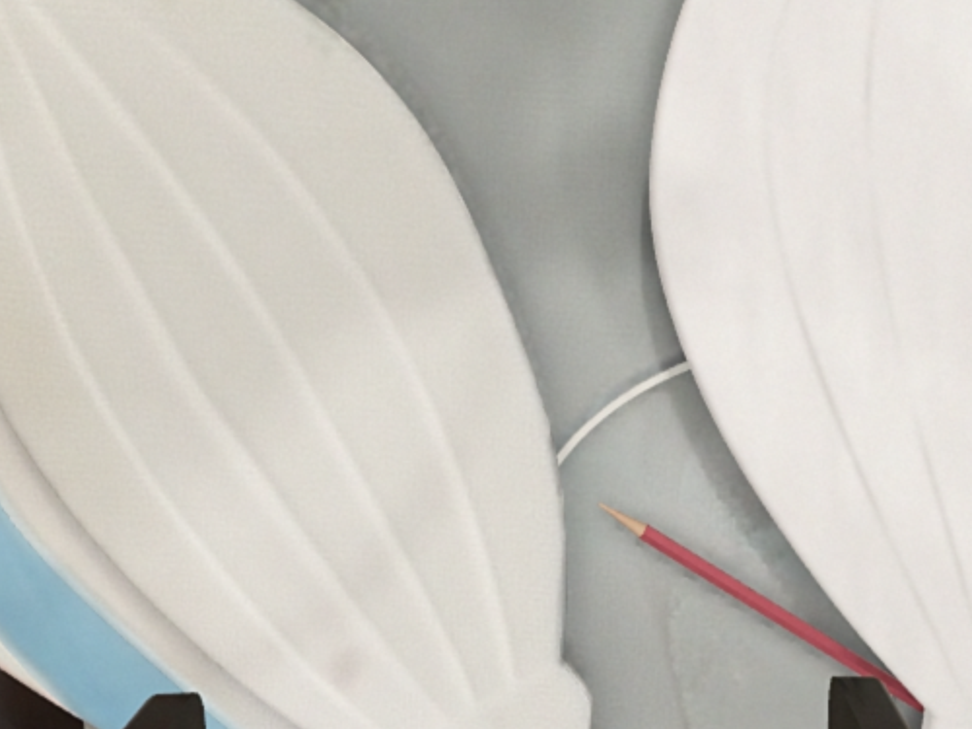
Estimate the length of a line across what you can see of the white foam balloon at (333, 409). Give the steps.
Actual size ≈ 16.3 cm
Edge pixels: (87, 533), (514, 319)
Size in pixels = √((514 − 87)² + (533 − 319)²) = 478 px
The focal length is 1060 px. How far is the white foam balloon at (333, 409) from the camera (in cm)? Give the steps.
Distance from the camera = focal length × actual size ÷ size in pixels = 1060 × 16.3 ÷ 478 = 36.1 cm
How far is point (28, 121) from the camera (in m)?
0.345
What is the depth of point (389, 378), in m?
0.354
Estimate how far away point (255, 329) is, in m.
0.353
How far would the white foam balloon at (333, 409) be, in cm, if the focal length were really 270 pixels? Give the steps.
Distance from the camera = focal length × actual size ÷ size in pixels = 270 × 16.3 ÷ 478 = 9.2 cm
